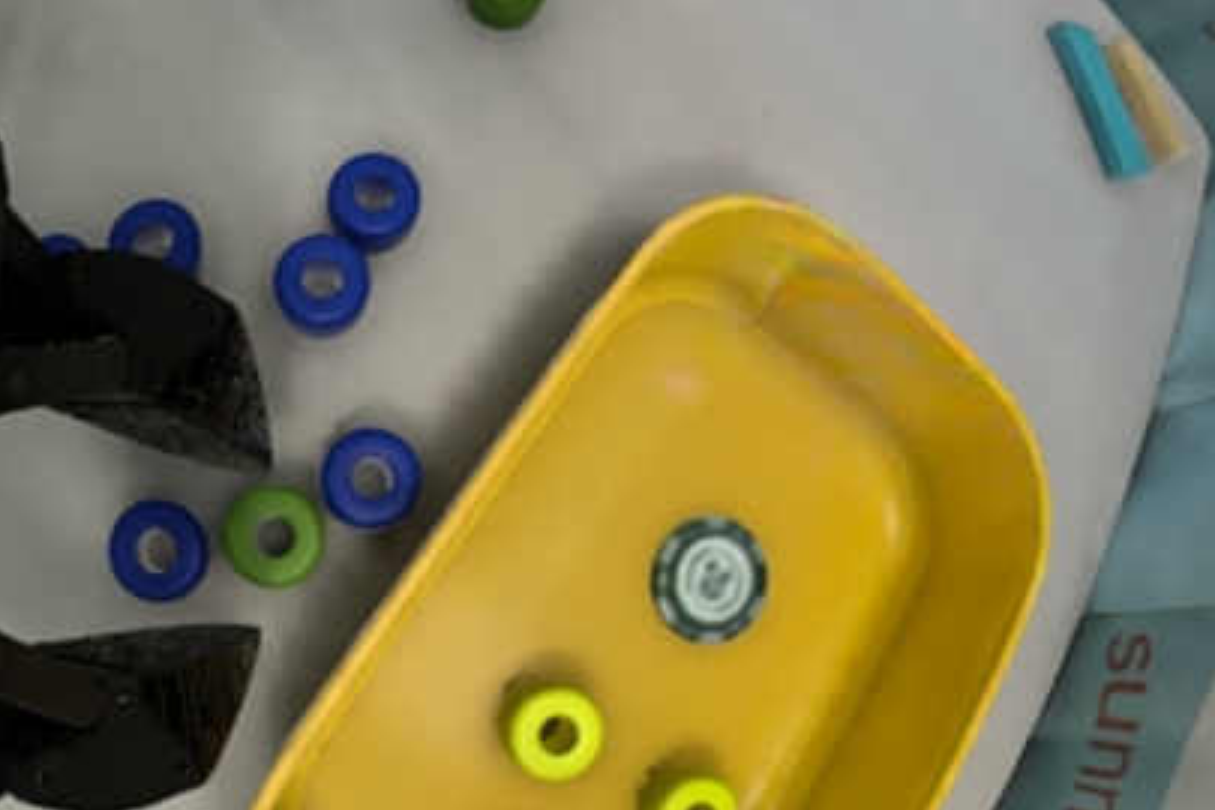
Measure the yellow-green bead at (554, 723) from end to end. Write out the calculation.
True size ≈ 2.7 cm
Endpoints: (516, 763), (584, 694)
Size in the image = √((584 − 516)² + (763 − 694)²) = 97 px
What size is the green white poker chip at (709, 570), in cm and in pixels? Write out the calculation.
True size ≈ 4.0 cm
Endpoints: (709, 516), (709, 644)
Size in the image = 644 − 516 = 128 px
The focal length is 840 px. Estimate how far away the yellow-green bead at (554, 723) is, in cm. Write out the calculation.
Distance from the camera = focal length × true size ÷ size in the image = 840 × 2.7 ÷ 97 = 23.4 cm
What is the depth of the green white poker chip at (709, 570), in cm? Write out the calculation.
Distance from the camera = focal length × true size ÷ size in the image = 840 × 4.0 ÷ 128 = 26.2 cm
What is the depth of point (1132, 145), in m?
0.367
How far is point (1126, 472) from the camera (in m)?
0.342
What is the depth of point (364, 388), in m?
0.240
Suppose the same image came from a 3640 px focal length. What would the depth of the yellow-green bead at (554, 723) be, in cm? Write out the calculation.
Distance from the camera = focal length × true size ÷ size in the image = 3640 × 2.7 ÷ 97 = 101.3 cm
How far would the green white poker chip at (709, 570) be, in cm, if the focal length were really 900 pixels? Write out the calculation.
Distance from the camera = focal length × true size ÷ size in the image = 900 × 4.0 ÷ 128 = 28.1 cm
